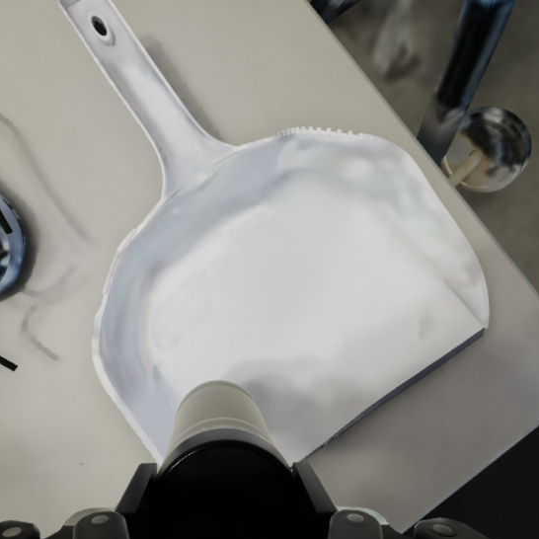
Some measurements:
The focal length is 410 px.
1. Relative to the gripper's current aim, how far over and up or down is the white dustpan at [274, 248]? (in mm)
Slide 38 millimeters right and 106 millimeters up.
2. Tool tip moves 100 millimeters along its heading. Still short of the white dustpan at [274, 248] afterwards? Write 1 for yes and 0 for no.
1
